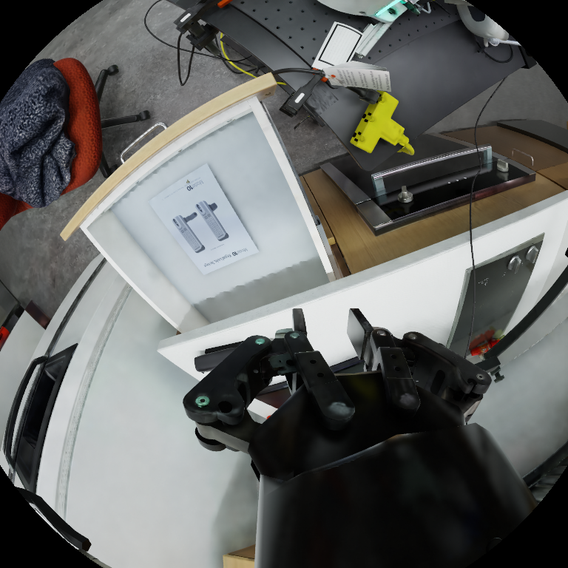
Find the difference in distance from the camera, the orange office chair seen at 83,169 versus the yellow power splitter seen at 368,132.
(A) 63.8 cm
(B) 36.1 cm
(C) 112.8 cm
(D) 20.4 cm
-> (D) 20.4 cm
I need to know which is nearer the camera, the point at 305,259 or the paper booklet seen at 205,206.
(A) the point at 305,259
(B) the paper booklet seen at 205,206
-> (B) the paper booklet seen at 205,206
Compare the depth of the point at 475,356 and the dark blue blanket seen at 47,175; which is closer to the camera?
(A) the point at 475,356
(B) the dark blue blanket seen at 47,175
-> (B) the dark blue blanket seen at 47,175
Of the two, the point at 315,129 and the drawer seen at 251,167, which is closest to the camera?
(A) the drawer seen at 251,167
(B) the point at 315,129
-> (A) the drawer seen at 251,167
